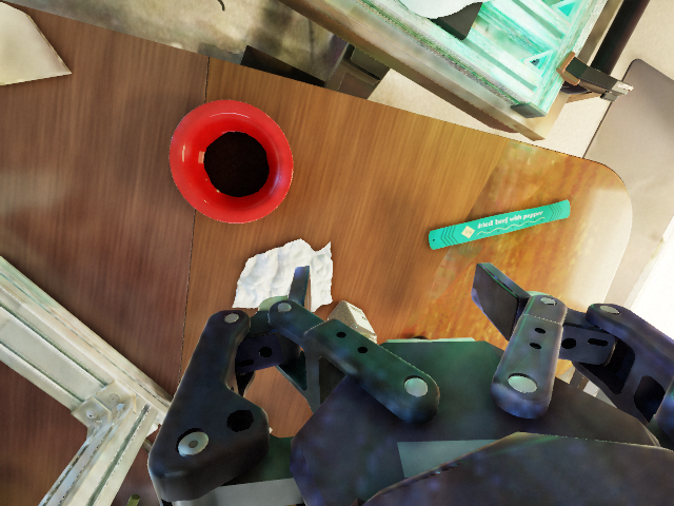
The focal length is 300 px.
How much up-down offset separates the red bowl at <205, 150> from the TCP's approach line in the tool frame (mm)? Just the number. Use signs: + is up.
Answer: +49
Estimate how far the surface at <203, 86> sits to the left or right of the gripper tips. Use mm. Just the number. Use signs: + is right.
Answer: -193
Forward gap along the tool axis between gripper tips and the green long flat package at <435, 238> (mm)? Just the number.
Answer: 309
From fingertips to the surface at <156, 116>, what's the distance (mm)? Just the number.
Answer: 388
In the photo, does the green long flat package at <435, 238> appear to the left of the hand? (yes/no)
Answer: no
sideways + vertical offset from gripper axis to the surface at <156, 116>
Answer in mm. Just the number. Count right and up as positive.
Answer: -254, +90
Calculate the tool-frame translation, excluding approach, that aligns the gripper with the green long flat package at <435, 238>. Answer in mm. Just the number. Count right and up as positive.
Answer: +140, -90
